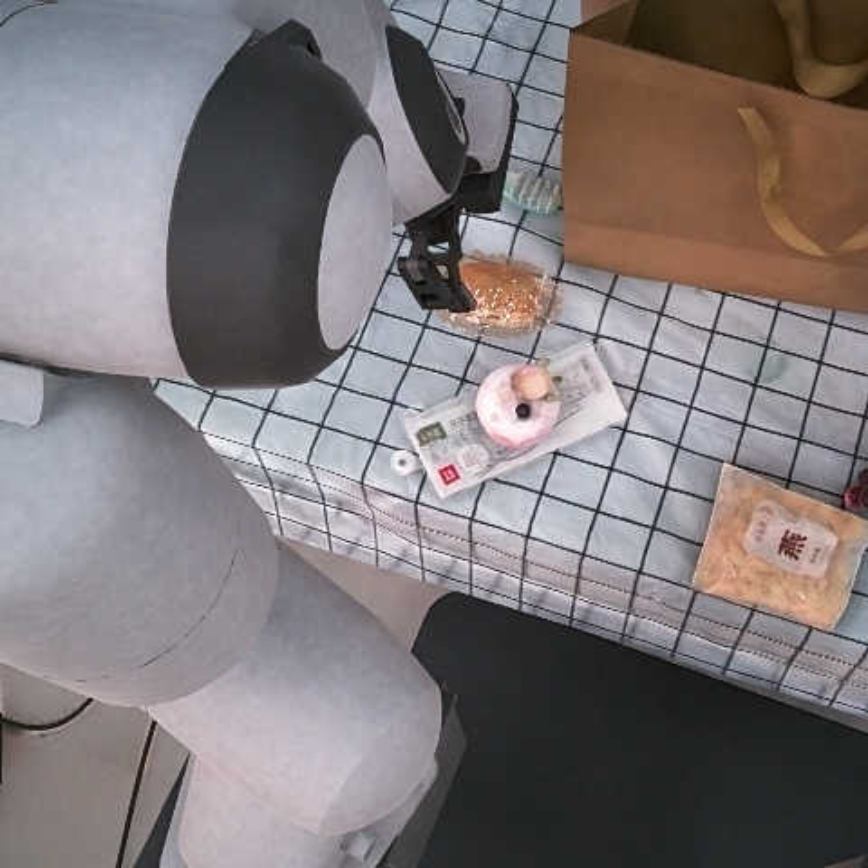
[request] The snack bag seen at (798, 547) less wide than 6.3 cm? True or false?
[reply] false
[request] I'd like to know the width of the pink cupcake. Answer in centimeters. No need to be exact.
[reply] roughly 7 cm
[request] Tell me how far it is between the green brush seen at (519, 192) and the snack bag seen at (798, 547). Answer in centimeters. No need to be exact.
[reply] roughly 41 cm
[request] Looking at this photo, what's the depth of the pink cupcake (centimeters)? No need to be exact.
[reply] roughly 103 cm
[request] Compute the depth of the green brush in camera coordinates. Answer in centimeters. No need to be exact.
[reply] roughly 116 cm
